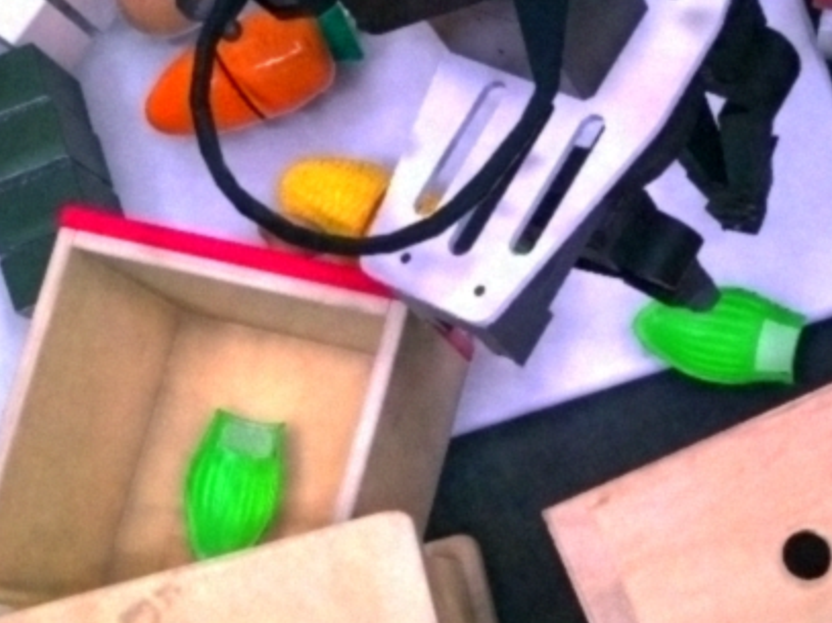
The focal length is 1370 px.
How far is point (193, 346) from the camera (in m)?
0.498
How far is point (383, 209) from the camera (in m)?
0.340
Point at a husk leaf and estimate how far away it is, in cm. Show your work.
Pixel: (745, 354)
Edges: (635, 315), (794, 349)
Span in pixels = sqrt((794 - 635)**2 + (349 - 315)**2) = 163 px
Actual span ~ 5.5 cm
Depth = focal length * actual span / span in pixels = 1370 * 5.5 / 163 = 46.2 cm
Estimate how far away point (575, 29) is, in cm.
30.9
